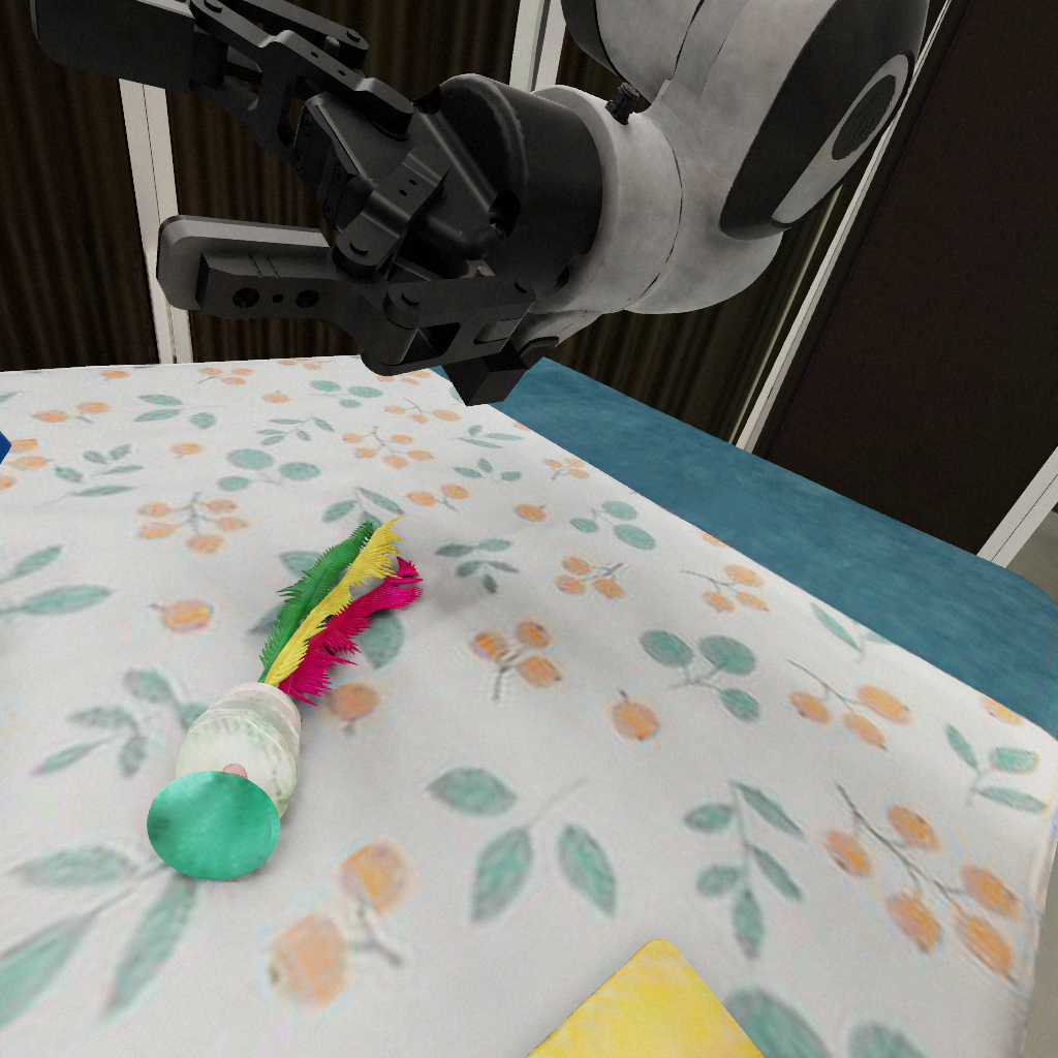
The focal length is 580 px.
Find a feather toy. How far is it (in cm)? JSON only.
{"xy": [232, 744], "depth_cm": 19.3}
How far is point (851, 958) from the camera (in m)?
0.204
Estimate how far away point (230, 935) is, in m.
0.175
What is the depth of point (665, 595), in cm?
37.4
